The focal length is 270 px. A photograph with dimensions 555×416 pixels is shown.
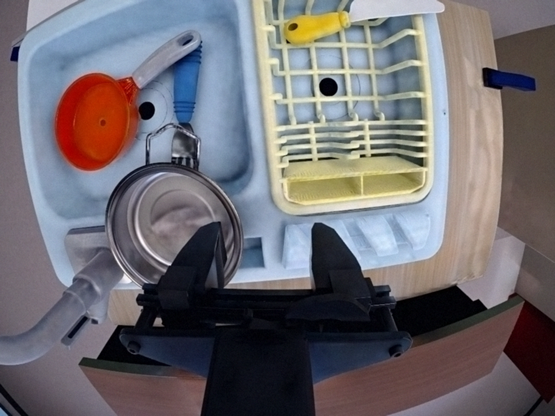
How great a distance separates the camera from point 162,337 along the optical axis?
7.4 centimetres

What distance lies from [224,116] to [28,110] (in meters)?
0.198

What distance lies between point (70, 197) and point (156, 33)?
187 mm

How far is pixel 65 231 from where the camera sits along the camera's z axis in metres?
0.195

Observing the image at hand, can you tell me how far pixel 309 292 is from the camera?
0.098m

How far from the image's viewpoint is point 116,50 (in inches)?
8.12

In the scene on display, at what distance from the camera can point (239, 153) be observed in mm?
242

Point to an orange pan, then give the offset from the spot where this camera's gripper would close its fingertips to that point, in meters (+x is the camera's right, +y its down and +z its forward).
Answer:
[101,111], offset (-0.168, -0.114, 0.078)

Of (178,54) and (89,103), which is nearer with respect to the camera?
(178,54)

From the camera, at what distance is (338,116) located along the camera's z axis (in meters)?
0.230

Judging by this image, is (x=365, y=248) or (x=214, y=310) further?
(x=365, y=248)

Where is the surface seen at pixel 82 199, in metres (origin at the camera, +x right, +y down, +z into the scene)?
(-0.209, -0.010, 0.236)

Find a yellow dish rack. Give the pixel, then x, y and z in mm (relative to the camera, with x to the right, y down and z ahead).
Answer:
(355, 189), at (60, -14, 200)

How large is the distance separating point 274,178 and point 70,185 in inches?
8.75

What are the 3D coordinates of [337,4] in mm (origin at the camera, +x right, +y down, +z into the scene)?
(53, -179, 185)

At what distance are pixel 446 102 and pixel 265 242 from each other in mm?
188

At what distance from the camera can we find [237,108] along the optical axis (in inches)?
8.96

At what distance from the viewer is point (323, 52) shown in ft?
0.694

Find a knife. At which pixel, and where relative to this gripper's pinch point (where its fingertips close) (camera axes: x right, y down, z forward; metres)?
(301, 34), offset (0.025, -0.160, 0.051)

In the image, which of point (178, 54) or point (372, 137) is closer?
point (178, 54)
